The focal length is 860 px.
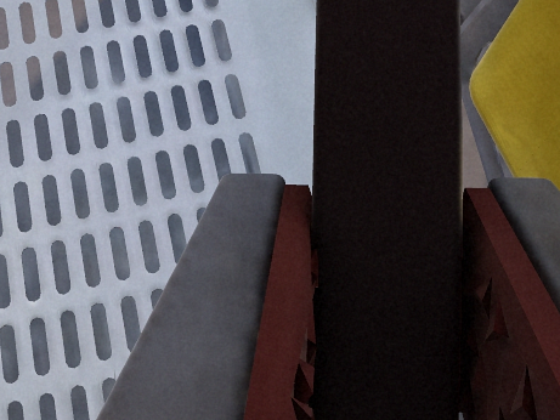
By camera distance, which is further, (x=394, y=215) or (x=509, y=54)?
(x=509, y=54)

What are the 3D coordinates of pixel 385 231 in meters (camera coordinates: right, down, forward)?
(0.008, 0.002, 0.062)

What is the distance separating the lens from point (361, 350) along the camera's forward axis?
0.062 meters

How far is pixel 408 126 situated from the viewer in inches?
2.48

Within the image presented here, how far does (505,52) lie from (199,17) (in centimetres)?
13.0

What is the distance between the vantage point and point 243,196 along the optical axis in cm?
6.7

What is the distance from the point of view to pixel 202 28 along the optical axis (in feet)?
1.105

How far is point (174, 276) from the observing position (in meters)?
0.053

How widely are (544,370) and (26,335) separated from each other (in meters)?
0.267

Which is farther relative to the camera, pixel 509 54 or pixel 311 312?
pixel 509 54

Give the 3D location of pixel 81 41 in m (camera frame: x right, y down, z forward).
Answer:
(-0.077, -0.065, 0.336)

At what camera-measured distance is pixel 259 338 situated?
4.6 cm

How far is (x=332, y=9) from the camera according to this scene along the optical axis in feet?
0.215

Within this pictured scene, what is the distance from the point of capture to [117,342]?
0.286 m

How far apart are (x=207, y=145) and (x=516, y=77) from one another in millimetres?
115

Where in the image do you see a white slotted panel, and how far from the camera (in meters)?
(256, 12), 0.340 meters

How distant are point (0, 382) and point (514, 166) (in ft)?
0.587

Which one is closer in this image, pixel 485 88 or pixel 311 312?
pixel 311 312
